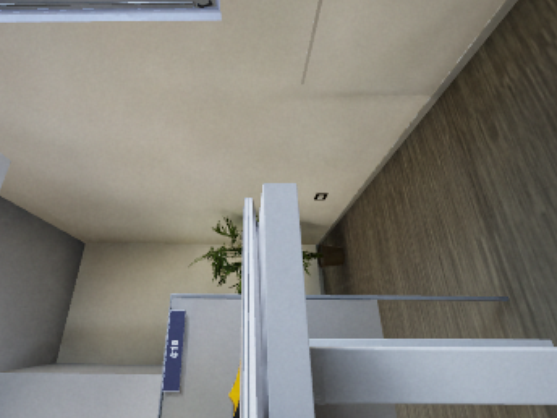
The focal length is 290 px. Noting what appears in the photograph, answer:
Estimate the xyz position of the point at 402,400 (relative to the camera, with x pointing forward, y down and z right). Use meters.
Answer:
(0.313, 0.190, 0.118)

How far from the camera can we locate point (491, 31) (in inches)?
44.58

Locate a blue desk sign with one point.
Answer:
[175,318]

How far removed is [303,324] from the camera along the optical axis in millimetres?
180

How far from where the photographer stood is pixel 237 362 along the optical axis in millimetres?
900

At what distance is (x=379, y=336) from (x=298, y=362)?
92.1 centimetres

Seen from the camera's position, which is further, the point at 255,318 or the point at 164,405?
the point at 164,405

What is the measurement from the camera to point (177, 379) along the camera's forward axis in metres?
0.848

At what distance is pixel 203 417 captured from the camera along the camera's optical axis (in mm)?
834

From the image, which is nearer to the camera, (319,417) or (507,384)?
(507,384)

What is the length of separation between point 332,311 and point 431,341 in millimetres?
276

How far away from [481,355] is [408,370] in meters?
0.080

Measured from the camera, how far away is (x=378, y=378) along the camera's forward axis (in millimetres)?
318

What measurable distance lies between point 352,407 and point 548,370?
0.696 meters

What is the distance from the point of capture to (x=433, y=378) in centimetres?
32.5

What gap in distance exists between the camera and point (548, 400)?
0.331m

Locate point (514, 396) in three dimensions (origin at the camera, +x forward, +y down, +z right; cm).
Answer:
(32.8, 18.6, 22.8)

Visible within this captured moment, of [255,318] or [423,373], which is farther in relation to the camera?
[423,373]
